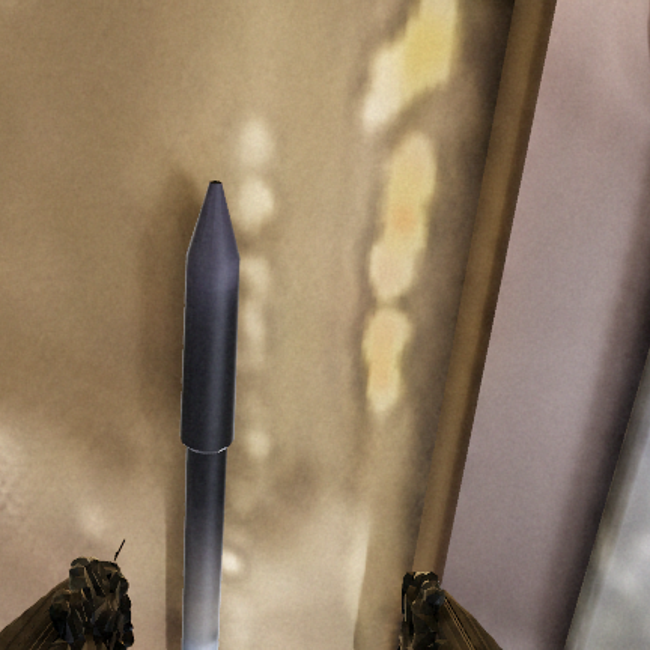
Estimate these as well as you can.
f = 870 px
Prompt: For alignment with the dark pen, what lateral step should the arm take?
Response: 0.012 metres left

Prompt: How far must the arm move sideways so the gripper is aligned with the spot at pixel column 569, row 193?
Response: 0.044 metres right

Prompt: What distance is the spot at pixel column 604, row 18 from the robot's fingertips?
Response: 0.092 metres

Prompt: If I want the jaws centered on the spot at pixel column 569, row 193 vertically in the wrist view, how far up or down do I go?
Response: 0.032 metres up

